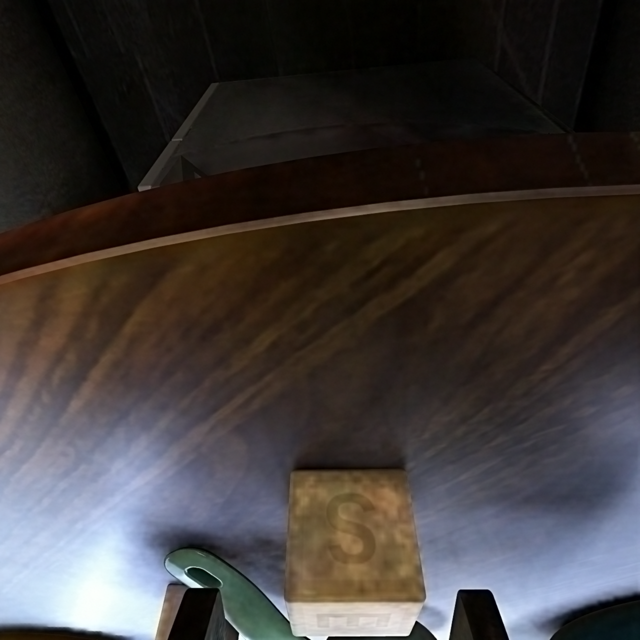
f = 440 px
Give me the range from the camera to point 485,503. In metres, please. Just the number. 0.128
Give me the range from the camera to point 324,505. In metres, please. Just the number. 0.106
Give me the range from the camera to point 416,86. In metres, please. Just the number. 0.778
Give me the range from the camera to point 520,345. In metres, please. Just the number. 0.084
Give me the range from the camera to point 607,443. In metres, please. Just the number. 0.107
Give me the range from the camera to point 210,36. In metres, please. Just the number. 0.933
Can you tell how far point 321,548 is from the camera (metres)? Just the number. 0.099
